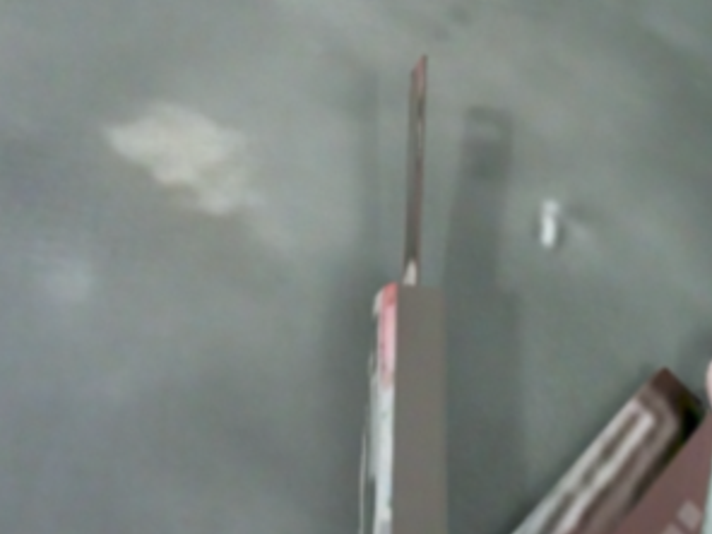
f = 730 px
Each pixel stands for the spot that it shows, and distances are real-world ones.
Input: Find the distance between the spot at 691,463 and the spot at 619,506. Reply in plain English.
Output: Around 2.5 cm.
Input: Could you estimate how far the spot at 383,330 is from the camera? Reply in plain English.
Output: Approximately 15.0 cm.
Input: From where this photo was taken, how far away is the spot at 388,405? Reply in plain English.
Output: Depth: 14.3 cm.
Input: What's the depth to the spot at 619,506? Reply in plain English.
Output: 17.1 cm, roughly.
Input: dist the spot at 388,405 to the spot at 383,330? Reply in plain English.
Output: The distance is about 1.6 cm.
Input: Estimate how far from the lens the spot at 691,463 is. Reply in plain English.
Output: Somewhere near 18.0 cm.
